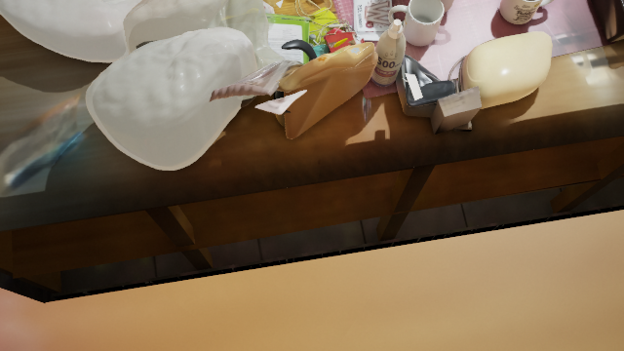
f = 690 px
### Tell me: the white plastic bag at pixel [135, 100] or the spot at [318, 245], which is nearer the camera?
The white plastic bag at pixel [135, 100].

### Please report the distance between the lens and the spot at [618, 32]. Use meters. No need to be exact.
1.6 metres.

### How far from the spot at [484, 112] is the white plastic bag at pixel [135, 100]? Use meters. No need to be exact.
0.8 metres.

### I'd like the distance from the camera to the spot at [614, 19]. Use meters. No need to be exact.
1.6 metres.

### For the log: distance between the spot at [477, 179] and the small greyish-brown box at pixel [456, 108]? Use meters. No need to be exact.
0.5 metres.

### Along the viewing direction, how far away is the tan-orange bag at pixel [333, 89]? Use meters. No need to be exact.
1.4 metres.

